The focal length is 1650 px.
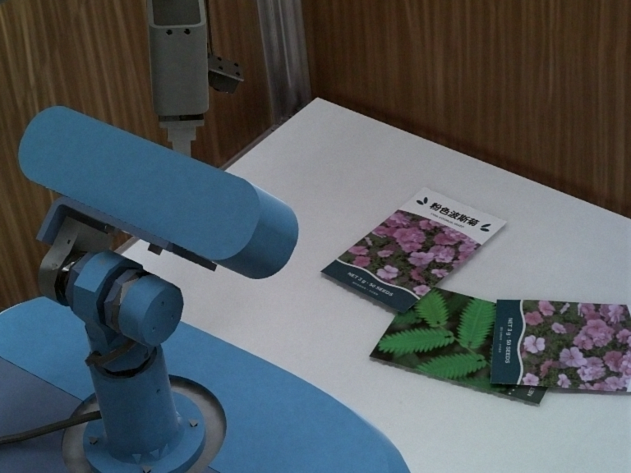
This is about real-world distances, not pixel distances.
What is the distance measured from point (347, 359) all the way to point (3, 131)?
16.07 inches

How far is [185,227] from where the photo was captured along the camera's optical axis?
807mm

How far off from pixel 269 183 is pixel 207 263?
984 millimetres

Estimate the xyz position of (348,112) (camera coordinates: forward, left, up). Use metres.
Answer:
(1.905, -0.038, 0.142)

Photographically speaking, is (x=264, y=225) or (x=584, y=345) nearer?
(x=264, y=225)

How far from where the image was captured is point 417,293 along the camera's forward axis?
5.411 feet

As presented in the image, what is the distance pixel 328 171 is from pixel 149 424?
0.966 metres

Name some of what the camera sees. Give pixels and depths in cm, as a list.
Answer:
- pink flower seed packet (402, 272): 167.7 cm

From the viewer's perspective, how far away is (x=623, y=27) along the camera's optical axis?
63.27 inches

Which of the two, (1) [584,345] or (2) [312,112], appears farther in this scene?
(2) [312,112]

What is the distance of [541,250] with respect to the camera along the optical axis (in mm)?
1693

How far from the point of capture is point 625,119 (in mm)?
1671

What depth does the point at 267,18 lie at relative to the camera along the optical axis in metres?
1.890

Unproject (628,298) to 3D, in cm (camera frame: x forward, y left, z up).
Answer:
(162.6, -30.8, -6.1)

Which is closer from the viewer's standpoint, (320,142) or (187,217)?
(187,217)

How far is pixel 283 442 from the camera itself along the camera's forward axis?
0.897 meters

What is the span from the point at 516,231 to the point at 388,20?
0.924 ft

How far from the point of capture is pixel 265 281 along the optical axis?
1698 millimetres
